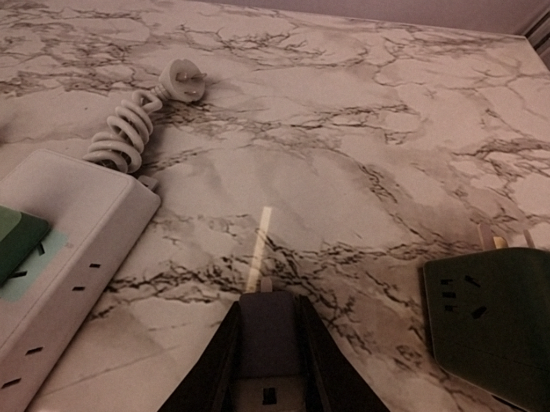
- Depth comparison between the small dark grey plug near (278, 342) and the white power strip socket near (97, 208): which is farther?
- the white power strip socket
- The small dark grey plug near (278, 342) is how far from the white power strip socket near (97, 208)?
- 4.8 inches
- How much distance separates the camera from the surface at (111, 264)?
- 4.5 inches
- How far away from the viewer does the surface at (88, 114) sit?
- 7.0 inches
